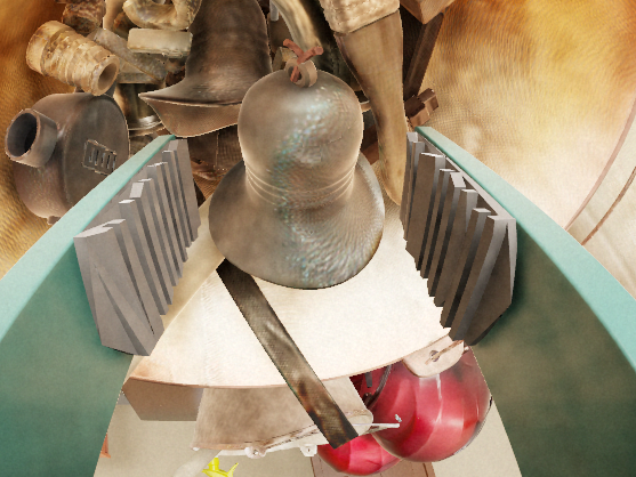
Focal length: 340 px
The real-world distance between the cream threaded fitting at pixel (56, 38) and the spot at (174, 273) is approximately 11 centimetres.
As for the cream threaded fitting at pixel (56, 38) and the dark strip at pixel (302, 377), the farther away is the dark strip.
The spot at (347, 40) lies at roughly 10 centimetres from the camera.
The spot at (56, 115) lies at roughly 10 centimetres from the camera.
Looking at the spot at (215, 442) and the spot at (174, 273), what sits nearer the lens is the spot at (174, 273).
